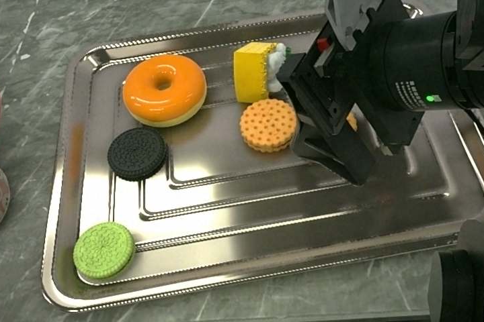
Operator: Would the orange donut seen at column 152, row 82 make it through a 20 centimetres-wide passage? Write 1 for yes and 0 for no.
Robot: 1
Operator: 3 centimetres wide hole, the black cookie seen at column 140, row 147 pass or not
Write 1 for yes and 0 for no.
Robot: 0
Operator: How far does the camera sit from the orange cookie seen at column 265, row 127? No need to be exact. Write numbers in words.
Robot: Forty-three centimetres
